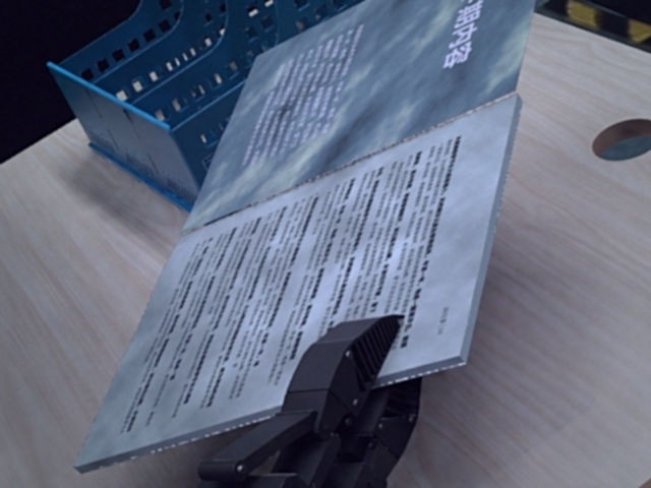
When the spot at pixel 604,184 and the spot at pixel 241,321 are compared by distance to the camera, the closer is the spot at pixel 241,321.
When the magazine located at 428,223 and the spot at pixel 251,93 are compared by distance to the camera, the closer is the magazine located at 428,223.
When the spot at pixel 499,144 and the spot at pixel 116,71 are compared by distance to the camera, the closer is the spot at pixel 499,144.
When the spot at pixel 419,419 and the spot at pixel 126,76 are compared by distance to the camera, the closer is the spot at pixel 419,419.
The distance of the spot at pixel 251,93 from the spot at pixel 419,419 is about 0.283 meters.
